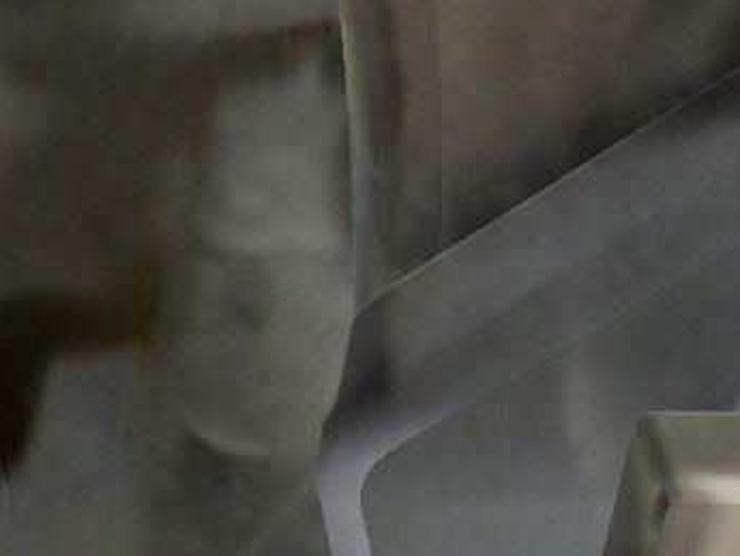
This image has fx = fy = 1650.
Check whether the distance from the camera to the point at x=354, y=69 is below 0.8 m. Yes or no?
Yes.
Check whether the distance from the camera to the point at x=734, y=488 is below 0.11 m. Yes or no?
No.
Check whether the distance from the camera to the point at x=588, y=61 is below 1 m. Yes or no?
Yes.
Check whether the distance from the camera to the point at x=726, y=230 is below 0.7 m. Yes or no?
Yes.
Check whether the distance from the camera to the point at x=460, y=202 is below 0.2 m. Yes or no?
No.
Check whether the distance from the camera to the point at x=655, y=254 is below 0.17 m. Yes or no?
No.
